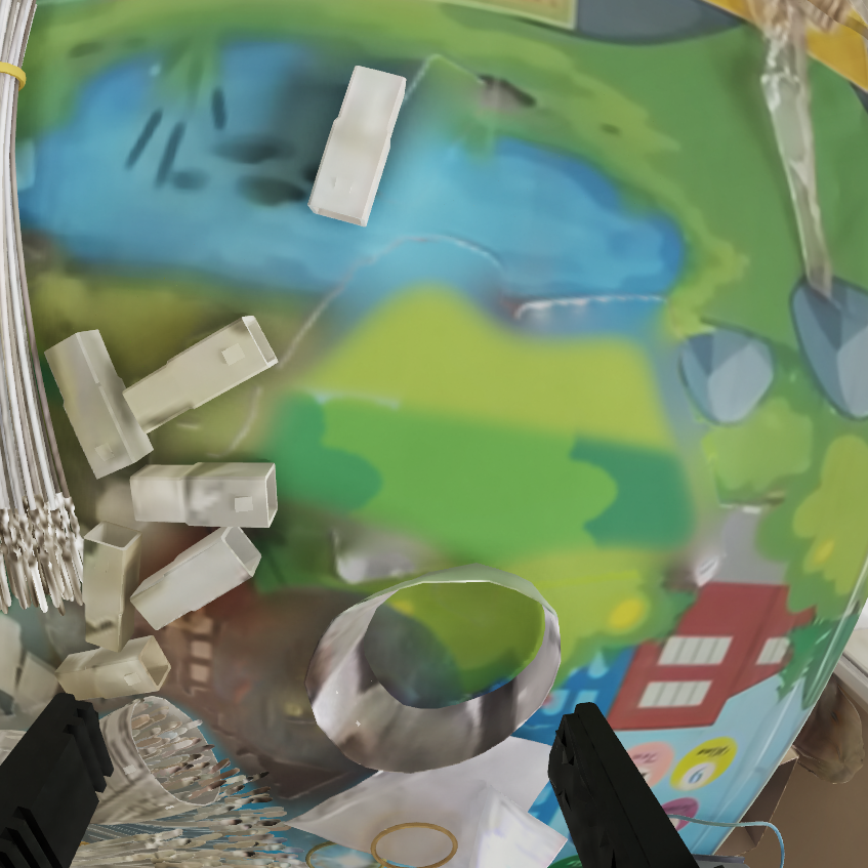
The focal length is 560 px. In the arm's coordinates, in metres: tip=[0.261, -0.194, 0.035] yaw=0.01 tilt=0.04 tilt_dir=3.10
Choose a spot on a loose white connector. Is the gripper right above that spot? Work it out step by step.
Loose white connector: pixel (226, 560)
Going straight down, the gripper lands at: (331, 669)
Offset right in the image: about -0.019 m
Offset up in the image: about 0.021 m
Image right, in the arm's axes = (cos(yaw), sin(yaw)) = (cos(0.01), sin(0.01)) = (1.000, 0.010)
Image up, in the arm's axes = (-sin(yaw), cos(yaw)) = (-0.010, 1.000)
Move = offset right * image right + offset up * image up = -0.019 * (1.000, 0.010) + 0.021 * (-0.010, 1.000) = (-0.019, 0.021) m
Target = tip + move = (0.261, -0.194) + (-0.019, 0.021) = (0.242, -0.173) m
Length of the move = sqrt((-0.019)^2 + 0.021^2) = 0.028 m
Lined up (within 0.02 m)? 0.028 >= 0.02, so no
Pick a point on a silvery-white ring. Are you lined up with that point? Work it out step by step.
Silvery-white ring: pixel (384, 720)
Going straight down, the gripper lands at: (331, 669)
Offset right in the image: about 0.011 m
Offset up in the image: about -0.018 m
Image right, in the arm's axes = (cos(yaw), sin(yaw)) = (cos(0.01), sin(0.01)) = (1.000, 0.010)
Image up, in the arm's axes = (-sin(yaw), cos(yaw)) = (-0.010, 1.000)
Move = offset right * image right + offset up * image up = 0.011 * (1.000, 0.010) + (-0.018) * (-0.010, 1.000) = (0.011, -0.018) m
Target = tip + move = (0.261, -0.194) + (0.011, -0.018) = (0.272, -0.212) m
Length of the move = sqrt(0.011^2 + (-0.018)^2) = 0.021 m
Lined up (within 0.02 m)? 0.021 >= 0.02, so no
